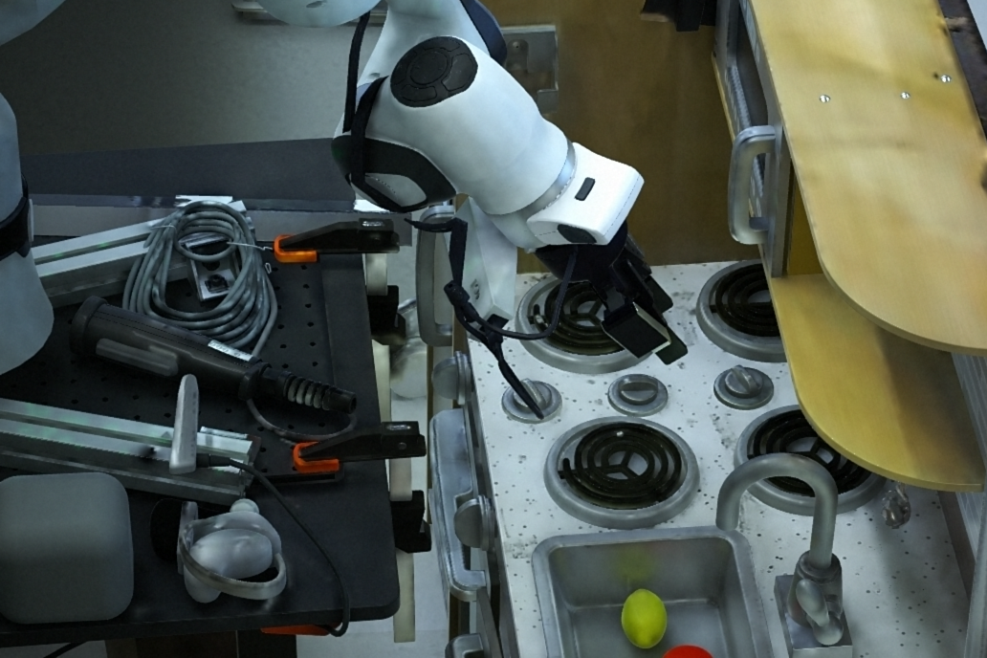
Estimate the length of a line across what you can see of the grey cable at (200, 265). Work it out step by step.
Actual size ≈ 11.9 cm
Endpoints: (143, 245), (274, 292)
Apparent size = sqrt((274 - 143)^2 + (292 - 245)^2) = 139 px
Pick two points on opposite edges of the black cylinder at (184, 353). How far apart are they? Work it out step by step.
Actual size ≈ 25.6 cm
Endpoints: (71, 321), (357, 403)
Apparent size = sqrt((357 - 71)^2 + (403 - 321)^2) = 298 px
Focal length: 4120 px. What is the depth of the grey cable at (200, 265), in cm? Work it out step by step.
Distance from the camera = focal length * actual size / apparent size = 4120 * 11.9 / 139 = 352.7 cm
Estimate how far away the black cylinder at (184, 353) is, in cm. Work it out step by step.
Distance from the camera = focal length * actual size / apparent size = 4120 * 25.6 / 298 = 353.9 cm
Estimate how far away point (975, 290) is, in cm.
315.7
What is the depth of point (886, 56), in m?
3.379
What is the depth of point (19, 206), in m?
3.321
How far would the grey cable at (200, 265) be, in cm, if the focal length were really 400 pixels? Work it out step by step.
Distance from the camera = focal length * actual size / apparent size = 400 * 11.9 / 139 = 34.2 cm
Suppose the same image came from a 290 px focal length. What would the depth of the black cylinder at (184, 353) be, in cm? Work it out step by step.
Distance from the camera = focal length * actual size / apparent size = 290 * 25.6 / 298 = 24.9 cm
